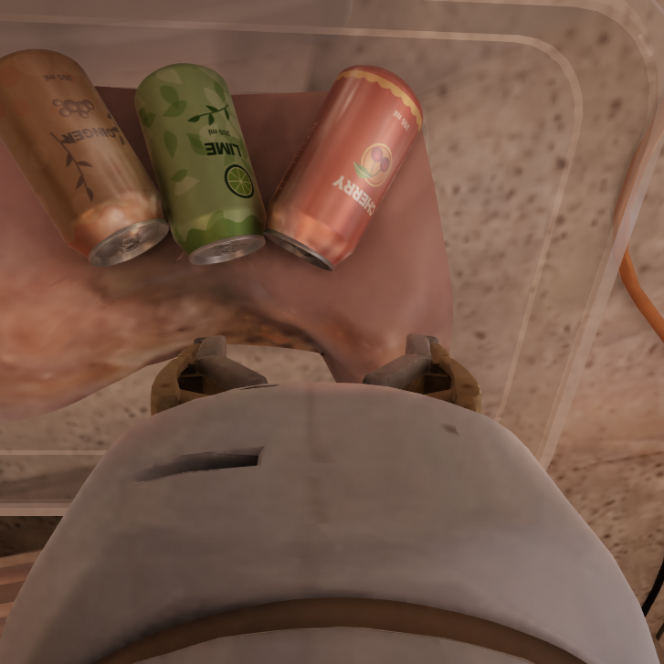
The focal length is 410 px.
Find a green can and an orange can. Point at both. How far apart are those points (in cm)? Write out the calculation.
Green can: at (189, 94), depth ≈ 25.6 cm
Orange can: at (62, 155), depth ≈ 23.1 cm
Difference in the image plane ≈ 8.1 cm
Depth difference = 25.6 - 23.1 = 2.5 cm
Straight-line distance = sqrt(difference in the image plane^2 + depth difference^2) = sqrt(8.1^2 + 2.5^2) = 8.5 cm
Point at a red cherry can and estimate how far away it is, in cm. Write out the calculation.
Position in the image: (340, 177)
Edge pixels: (296, 255), (394, 74)
Size in pixels = sqrt((394 - 296)^2 + (255 - 74)^2) = 206 px
Real size ≈ 12.5 cm
Distance from the camera = focal length * real size / size in pixels = 410 * 12.5 / 206 = 24.9 cm
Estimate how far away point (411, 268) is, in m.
0.304
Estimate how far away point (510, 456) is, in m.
0.061
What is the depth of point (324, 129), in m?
0.250
